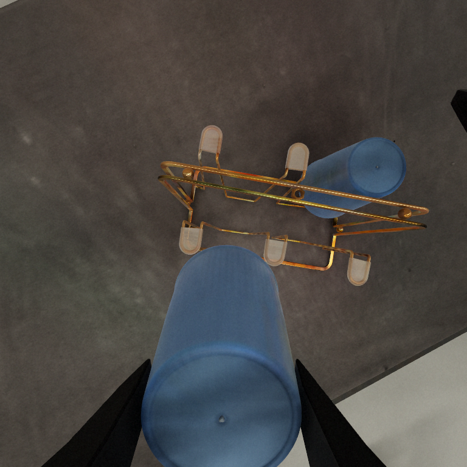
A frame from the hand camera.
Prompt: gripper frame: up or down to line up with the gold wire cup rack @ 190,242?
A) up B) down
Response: A

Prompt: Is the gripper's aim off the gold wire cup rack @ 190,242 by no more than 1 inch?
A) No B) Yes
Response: A

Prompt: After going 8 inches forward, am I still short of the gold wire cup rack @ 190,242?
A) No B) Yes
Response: A

